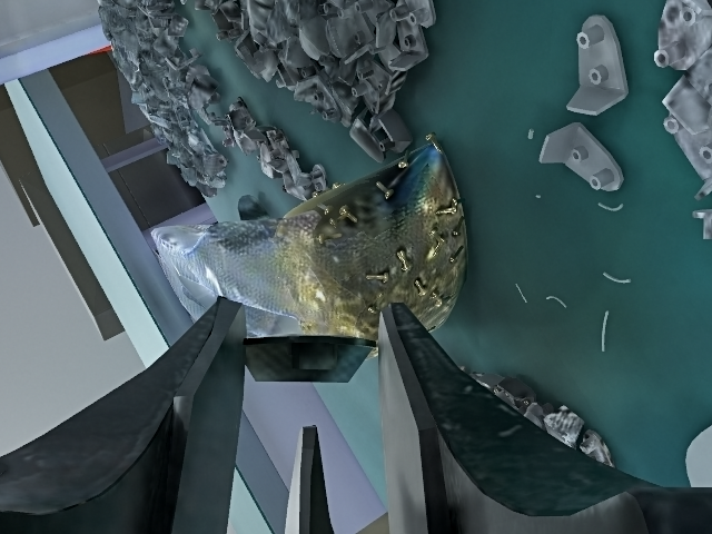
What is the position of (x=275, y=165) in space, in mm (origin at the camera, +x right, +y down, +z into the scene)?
(-55, -70, 517)

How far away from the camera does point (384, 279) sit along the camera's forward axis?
0.33m

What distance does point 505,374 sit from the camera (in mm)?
387

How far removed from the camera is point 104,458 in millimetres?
78

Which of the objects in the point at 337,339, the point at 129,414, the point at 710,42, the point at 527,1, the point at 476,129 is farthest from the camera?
the point at 476,129

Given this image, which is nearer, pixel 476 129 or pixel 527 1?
pixel 527 1

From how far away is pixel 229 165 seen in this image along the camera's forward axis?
0.65 m

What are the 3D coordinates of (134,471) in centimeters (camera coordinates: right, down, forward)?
(-2.3, 2.1, 7.7)

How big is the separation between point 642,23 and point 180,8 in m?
0.43

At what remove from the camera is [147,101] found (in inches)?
28.22

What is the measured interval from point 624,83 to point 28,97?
6.029 ft

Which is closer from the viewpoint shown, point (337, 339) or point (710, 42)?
point (337, 339)

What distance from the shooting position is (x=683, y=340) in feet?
0.85

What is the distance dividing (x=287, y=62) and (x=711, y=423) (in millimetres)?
266

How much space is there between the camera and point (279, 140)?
1.645 ft

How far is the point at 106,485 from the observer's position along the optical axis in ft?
0.23

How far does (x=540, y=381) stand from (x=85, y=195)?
1.59 metres
